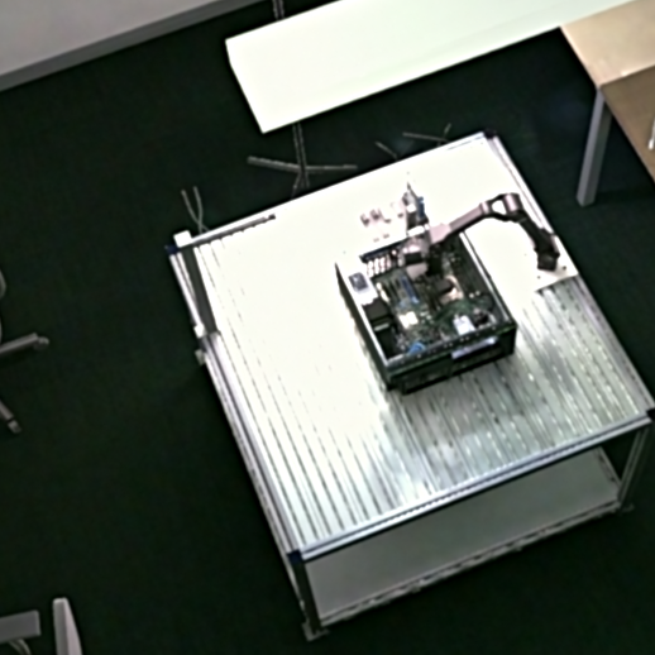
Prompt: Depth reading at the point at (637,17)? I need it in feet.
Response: 15.2 feet

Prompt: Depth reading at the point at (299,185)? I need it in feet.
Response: 16.5 feet

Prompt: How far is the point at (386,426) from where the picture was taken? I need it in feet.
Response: 12.4 feet

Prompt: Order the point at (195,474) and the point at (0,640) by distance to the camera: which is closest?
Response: the point at (0,640)

